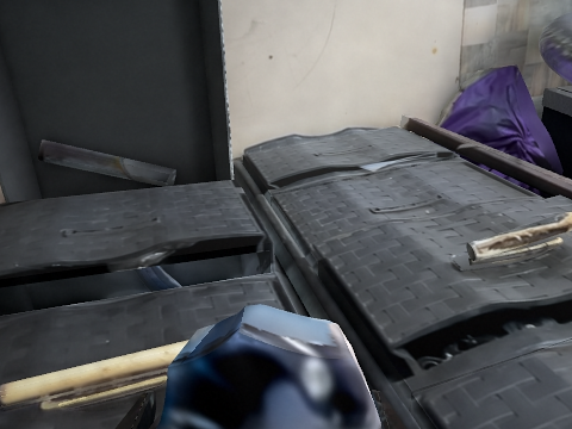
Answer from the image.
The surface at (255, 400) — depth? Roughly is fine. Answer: around 4 inches
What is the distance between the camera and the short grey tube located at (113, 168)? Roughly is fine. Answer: around 28 inches
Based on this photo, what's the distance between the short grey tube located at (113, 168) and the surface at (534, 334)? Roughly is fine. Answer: around 23 inches
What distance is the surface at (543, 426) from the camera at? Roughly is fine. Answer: around 11 inches
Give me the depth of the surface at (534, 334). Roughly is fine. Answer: around 14 inches
